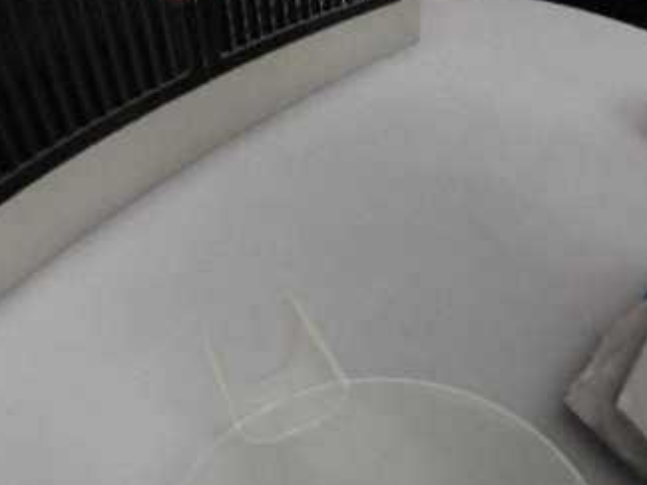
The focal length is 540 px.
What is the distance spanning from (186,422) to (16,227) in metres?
0.140

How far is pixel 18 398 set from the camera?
20.8 cm

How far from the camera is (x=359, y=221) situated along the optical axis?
27.7 centimetres

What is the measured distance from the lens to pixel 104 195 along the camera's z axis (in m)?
0.286

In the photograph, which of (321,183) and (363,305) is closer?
(363,305)

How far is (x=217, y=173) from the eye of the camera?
1.048 feet

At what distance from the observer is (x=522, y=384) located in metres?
0.198

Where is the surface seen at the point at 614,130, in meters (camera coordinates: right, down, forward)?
(0.204, -0.087, 0.346)

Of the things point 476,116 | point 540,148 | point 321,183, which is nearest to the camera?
point 321,183

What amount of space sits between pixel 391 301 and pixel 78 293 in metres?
0.154

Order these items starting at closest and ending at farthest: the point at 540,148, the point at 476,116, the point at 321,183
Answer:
the point at 321,183, the point at 540,148, the point at 476,116

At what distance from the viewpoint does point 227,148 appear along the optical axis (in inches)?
13.43

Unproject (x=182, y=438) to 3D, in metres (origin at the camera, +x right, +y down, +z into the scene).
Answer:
(-0.054, 0.072, 0.190)

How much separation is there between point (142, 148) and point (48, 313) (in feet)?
0.345

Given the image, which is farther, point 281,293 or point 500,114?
point 500,114

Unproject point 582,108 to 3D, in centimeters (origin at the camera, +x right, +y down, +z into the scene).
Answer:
(19.1, -10.6, 36.9)

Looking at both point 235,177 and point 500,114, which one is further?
point 500,114

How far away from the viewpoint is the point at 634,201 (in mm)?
283

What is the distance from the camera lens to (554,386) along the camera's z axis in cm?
19.5

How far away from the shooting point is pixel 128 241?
0.279 meters

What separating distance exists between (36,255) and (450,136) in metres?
0.255

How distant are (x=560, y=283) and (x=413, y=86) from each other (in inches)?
8.38

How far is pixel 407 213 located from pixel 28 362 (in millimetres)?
201
